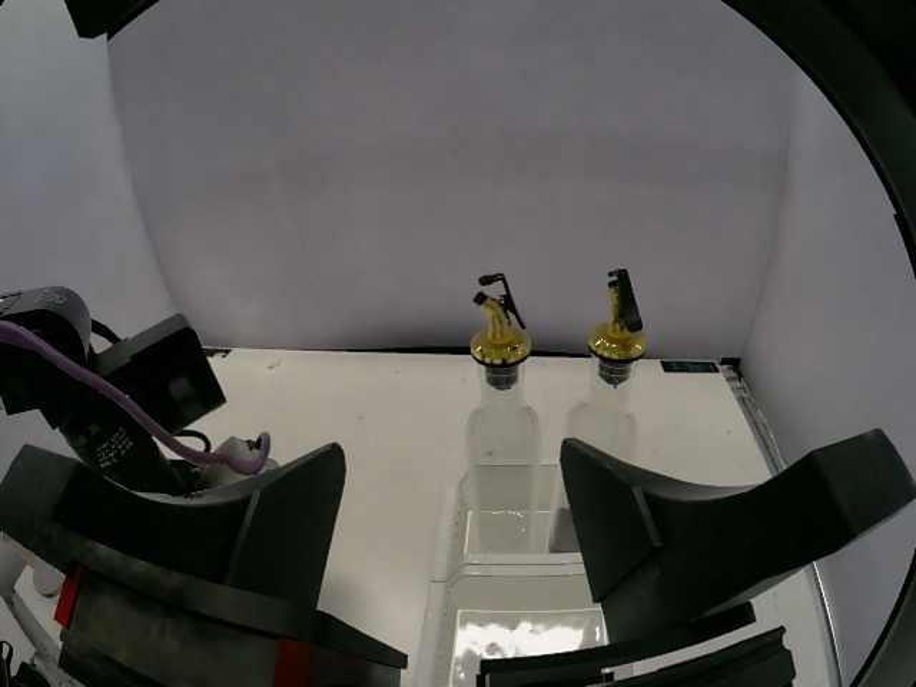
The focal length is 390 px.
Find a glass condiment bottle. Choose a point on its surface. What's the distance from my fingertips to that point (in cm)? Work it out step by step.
Where the fingertips would meet: pixel (451, 436), depth ≈ 13.9 cm
Glass condiment bottle: pixel (505, 483), depth ≈ 26.8 cm
Forward = object depth − fingertip depth = 26.8 − 13.9 = 12.9 cm
Right of the fingertips ≈ 3.7 cm
Down from the fingertips ≈ 6.7 cm
Total distance = √(forward² + right² + down²) = √(12.9² + 3.7² + 6.7²) = 15.0 cm
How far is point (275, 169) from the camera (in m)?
0.563
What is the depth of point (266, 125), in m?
0.518
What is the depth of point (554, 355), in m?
0.762
